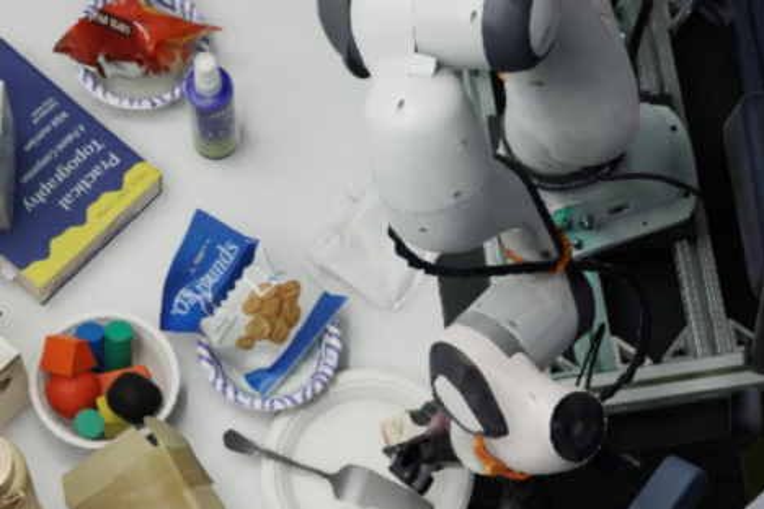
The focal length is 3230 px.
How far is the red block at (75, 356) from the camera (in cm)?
335.2
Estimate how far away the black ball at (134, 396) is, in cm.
342.8
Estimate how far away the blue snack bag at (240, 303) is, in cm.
340.9
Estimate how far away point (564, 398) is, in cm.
305.7
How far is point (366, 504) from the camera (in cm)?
339.6
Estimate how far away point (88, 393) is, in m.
3.369
